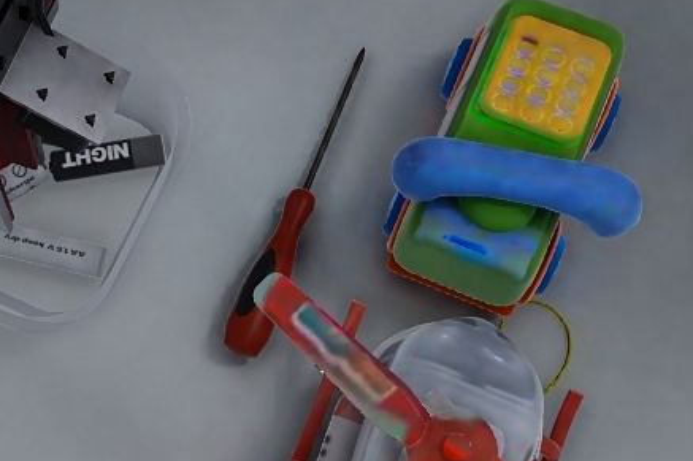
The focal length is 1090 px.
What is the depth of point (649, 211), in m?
0.46
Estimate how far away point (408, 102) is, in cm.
47.8
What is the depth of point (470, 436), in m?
0.33
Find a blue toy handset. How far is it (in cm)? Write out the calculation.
Location: (463, 171)
Endpoints: (393, 160), (642, 209)
Span in the image = sqrt((642 - 393)^2 + (209 - 160)^2) = 254 px
Real span: about 8.8 cm
Distance = focal length * real span / span in the image = 1090 * 8.8 / 254 = 37.8 cm
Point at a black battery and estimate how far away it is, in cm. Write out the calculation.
Location: (99, 157)
Endpoints: (49, 167), (164, 148)
Span in the image = sqrt((164 - 49)^2 + (167 - 148)^2) = 117 px
Real span: about 5.0 cm
Distance = focal length * real span / span in the image = 1090 * 5.0 / 117 = 46.6 cm
